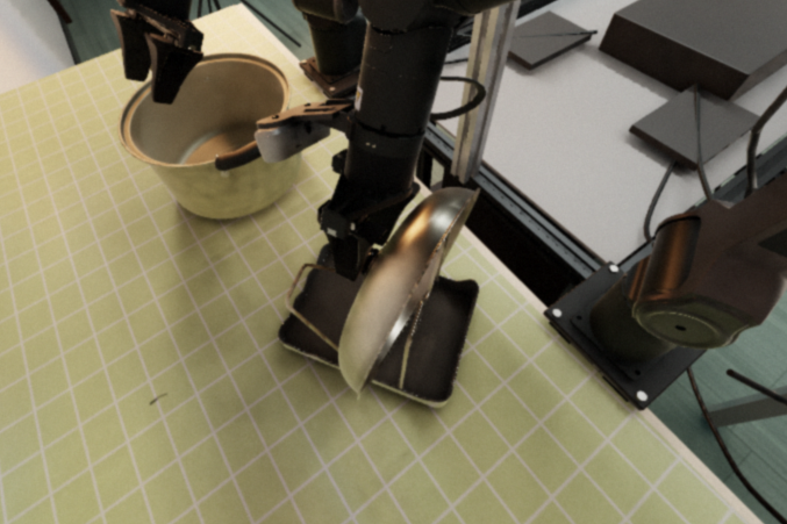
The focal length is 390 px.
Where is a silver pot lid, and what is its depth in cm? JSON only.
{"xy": [381, 310], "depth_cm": 26.5}
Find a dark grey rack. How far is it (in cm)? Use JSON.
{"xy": [421, 367], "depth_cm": 42.6}
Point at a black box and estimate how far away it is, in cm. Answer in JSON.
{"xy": [739, 44], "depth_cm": 60.8}
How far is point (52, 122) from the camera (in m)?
0.717
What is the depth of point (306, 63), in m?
0.726
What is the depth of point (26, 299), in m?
0.515
